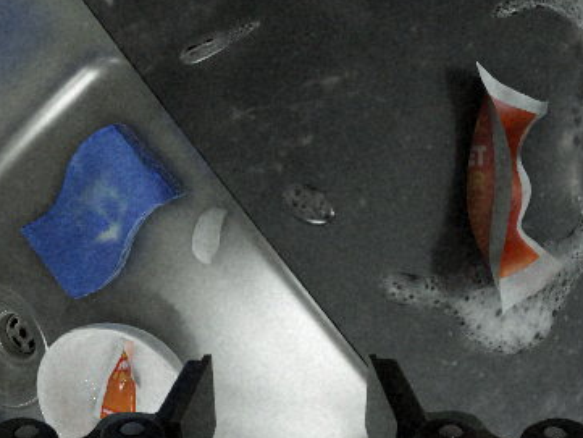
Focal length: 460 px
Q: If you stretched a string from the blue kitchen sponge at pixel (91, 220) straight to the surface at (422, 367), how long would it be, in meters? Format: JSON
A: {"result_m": 0.234}
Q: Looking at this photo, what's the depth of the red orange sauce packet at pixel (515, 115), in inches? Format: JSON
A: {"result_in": 6.2}
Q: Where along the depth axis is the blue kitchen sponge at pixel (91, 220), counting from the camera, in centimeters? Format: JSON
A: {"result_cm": 29.5}
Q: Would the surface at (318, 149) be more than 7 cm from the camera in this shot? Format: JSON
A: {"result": true}
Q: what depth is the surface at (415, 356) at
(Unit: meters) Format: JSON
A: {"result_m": 0.170}
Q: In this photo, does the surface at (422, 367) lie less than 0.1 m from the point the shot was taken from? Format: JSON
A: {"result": false}
